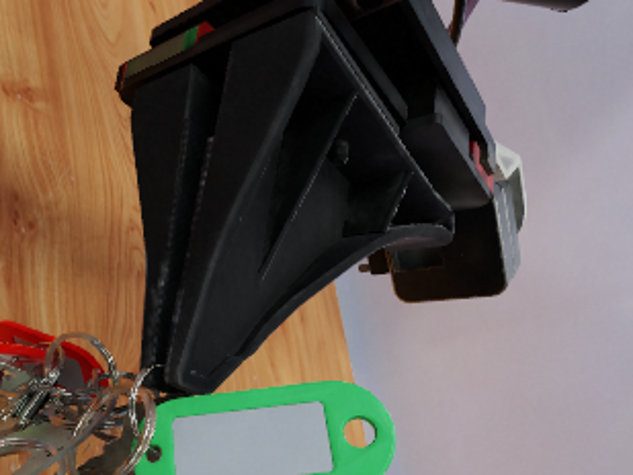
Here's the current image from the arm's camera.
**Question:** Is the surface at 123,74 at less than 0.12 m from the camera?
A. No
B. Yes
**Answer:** A

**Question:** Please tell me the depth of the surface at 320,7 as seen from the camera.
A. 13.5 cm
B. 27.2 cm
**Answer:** A

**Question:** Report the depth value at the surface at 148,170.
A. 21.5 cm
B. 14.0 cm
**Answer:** B

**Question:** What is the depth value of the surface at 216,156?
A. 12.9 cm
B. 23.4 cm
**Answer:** A

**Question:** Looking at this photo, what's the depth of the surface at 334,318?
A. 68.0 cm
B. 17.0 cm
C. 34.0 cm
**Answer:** A

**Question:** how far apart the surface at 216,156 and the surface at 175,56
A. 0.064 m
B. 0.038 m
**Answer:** B

